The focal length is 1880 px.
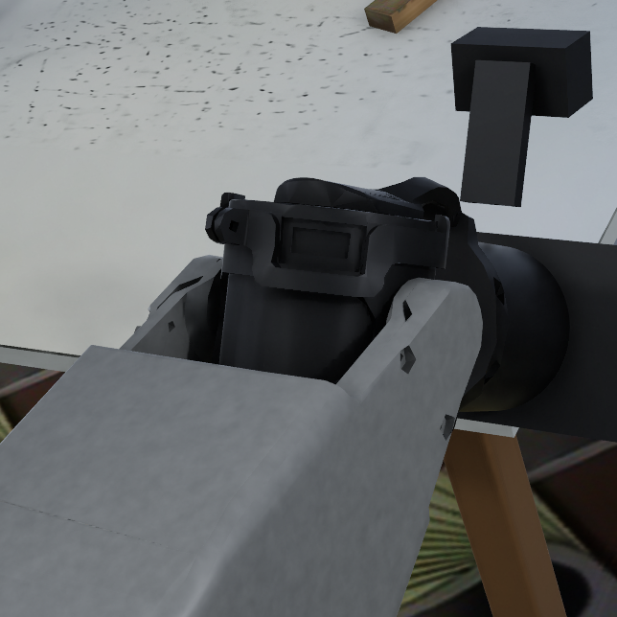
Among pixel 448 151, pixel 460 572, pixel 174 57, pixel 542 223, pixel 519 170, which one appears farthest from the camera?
pixel 460 572

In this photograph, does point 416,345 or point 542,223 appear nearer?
point 416,345

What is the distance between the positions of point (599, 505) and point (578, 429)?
88.0cm

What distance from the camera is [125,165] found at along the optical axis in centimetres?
106.3

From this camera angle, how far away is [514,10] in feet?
3.52

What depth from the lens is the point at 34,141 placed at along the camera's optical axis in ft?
3.65

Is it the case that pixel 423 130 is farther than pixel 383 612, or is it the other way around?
pixel 423 130

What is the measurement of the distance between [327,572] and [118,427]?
2.60 inches

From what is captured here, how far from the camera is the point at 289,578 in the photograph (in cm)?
46.4

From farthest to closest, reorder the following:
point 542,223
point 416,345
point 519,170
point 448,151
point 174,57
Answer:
1. point 174,57
2. point 448,151
3. point 542,223
4. point 519,170
5. point 416,345

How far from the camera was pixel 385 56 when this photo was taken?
107.4 cm

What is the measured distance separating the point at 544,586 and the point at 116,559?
60.3 cm

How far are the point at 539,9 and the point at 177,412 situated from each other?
63.6 centimetres

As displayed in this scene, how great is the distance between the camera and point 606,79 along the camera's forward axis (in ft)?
3.27

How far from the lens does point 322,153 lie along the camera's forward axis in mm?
1017

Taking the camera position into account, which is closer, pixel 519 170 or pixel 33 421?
pixel 33 421

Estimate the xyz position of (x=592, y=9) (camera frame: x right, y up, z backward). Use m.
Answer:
(0.158, 0.167, -1.052)

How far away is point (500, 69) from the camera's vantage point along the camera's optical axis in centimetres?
63.3

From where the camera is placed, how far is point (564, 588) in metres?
1.44

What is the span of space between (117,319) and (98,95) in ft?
0.73

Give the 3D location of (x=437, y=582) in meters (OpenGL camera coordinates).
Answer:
(0.101, -0.215, -1.476)

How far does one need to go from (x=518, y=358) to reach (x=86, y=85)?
598 mm

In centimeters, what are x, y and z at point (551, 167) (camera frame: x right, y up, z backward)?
(12.3, 7.1, -95.1)
